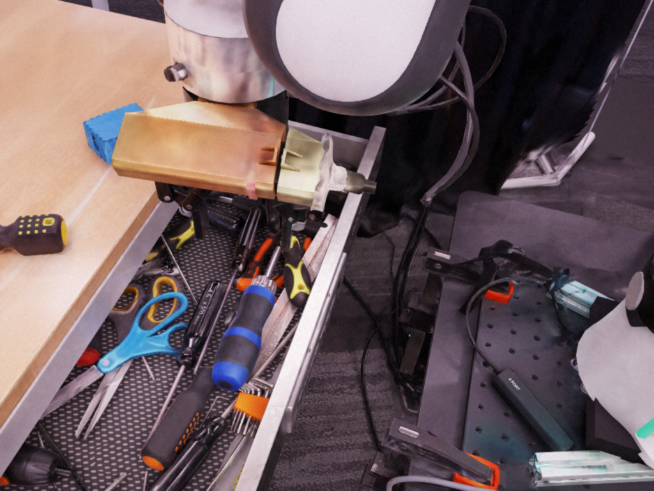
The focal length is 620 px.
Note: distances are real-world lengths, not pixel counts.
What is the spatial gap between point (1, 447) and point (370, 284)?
1291mm

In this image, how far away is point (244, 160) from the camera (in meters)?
0.383

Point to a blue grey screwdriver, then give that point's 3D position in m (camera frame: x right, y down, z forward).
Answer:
[237,346], at (-0.086, 0.097, 0.597)

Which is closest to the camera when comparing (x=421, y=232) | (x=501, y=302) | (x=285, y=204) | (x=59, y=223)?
(x=285, y=204)

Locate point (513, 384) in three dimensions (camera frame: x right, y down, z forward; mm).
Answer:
(185, 138, 618)

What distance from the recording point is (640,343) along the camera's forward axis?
52.6cm

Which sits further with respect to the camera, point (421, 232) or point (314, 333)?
point (421, 232)

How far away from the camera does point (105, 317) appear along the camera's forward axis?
58.1cm

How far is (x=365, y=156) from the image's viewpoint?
0.784m

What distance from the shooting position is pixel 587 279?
2.475ft

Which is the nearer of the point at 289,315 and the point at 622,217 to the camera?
the point at 289,315

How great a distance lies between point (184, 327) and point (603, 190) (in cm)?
179.2

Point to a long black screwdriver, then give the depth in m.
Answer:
[199,327], 0.627 m

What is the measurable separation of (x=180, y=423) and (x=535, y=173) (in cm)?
179.5

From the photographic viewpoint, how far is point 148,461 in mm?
535

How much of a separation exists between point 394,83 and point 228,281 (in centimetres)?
46.1

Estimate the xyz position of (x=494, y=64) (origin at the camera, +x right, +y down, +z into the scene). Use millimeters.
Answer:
(116, -125, 428)

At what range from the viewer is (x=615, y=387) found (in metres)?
0.557

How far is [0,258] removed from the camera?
0.548 meters

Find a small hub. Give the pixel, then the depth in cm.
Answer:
[513,395], 61.0 cm
